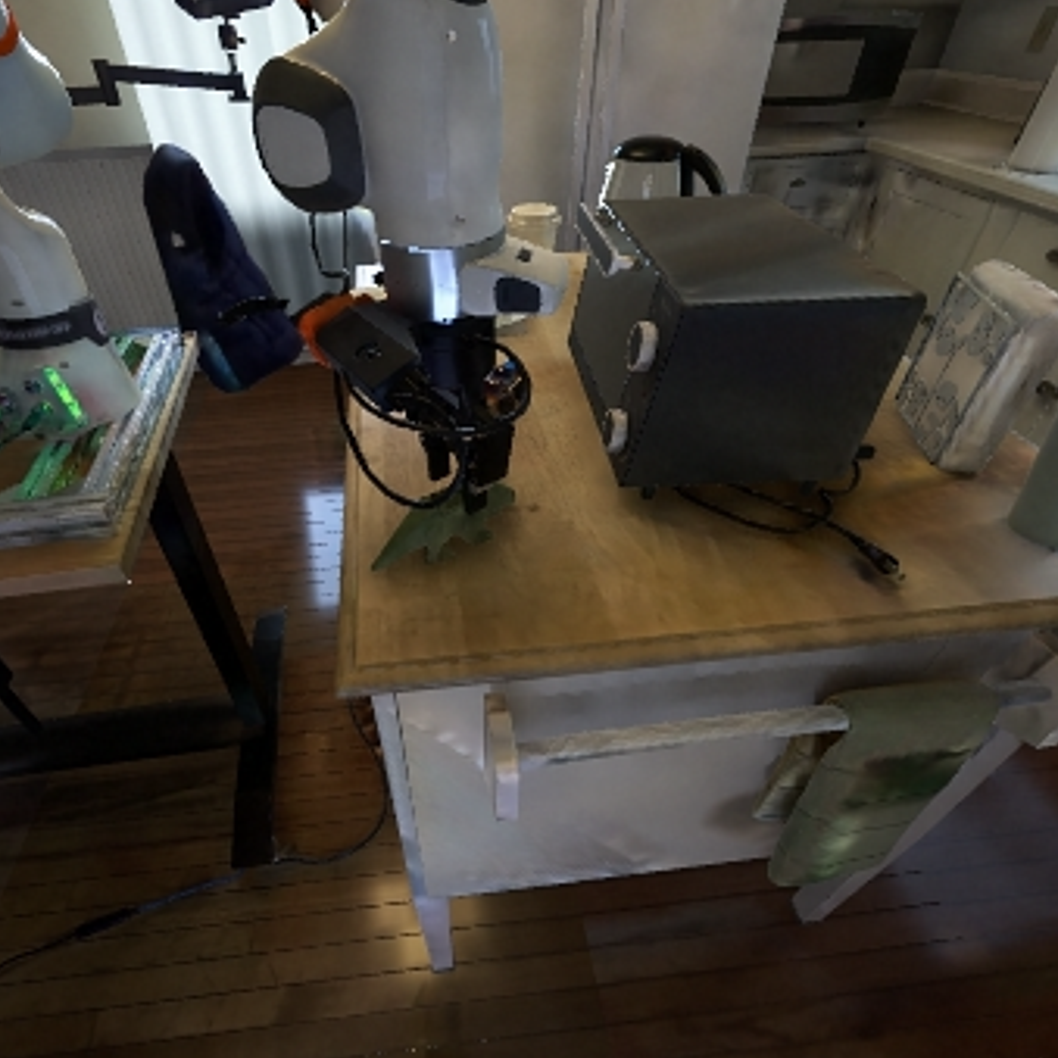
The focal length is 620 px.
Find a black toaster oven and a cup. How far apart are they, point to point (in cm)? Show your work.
Black toaster oven: at (750, 323), depth ~ 52.0 cm
Cup: at (1056, 485), depth ~ 54.8 cm
Offset in the image plane ~ 31.3 cm
Depth offset = 54.8 - 52.0 = 2.8 cm
Total distance = sqrt(offset in the image plane**2 + depth offset**2) = sqrt(31.3**2 + 2.8**2) = 31.4 cm
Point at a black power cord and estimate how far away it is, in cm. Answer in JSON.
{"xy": [878, 560], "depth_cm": 54.7}
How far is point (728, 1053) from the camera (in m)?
1.026
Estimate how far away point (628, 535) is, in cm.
61.4
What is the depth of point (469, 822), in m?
0.721
